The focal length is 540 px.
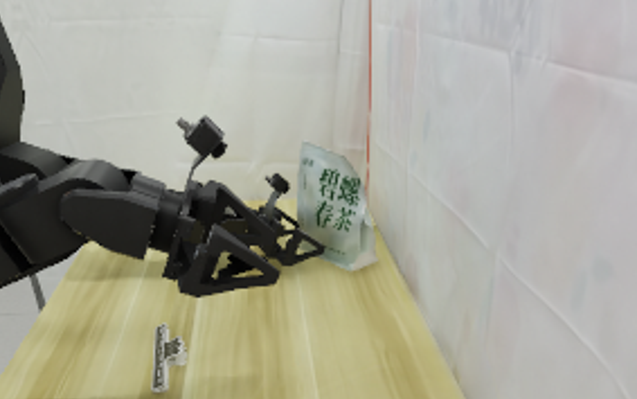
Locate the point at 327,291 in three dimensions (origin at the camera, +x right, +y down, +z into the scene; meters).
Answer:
(0.013, 0.161, 0.899)

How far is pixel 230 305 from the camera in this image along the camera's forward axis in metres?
0.854

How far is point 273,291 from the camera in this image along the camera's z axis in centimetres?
89.7

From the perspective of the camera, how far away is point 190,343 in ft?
2.467

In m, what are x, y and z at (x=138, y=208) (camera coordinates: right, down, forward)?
(-0.157, 0.011, 0.469)

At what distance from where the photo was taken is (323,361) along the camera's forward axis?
2.352 feet

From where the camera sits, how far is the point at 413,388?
0.666 m

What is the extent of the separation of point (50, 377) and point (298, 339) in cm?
34.1

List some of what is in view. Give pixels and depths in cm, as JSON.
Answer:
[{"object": "pale green tea pouch", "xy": [318, 190], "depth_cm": 99.3}]

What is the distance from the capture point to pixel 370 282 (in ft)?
3.053

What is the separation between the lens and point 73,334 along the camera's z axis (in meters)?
0.769

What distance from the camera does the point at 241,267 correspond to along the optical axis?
966mm
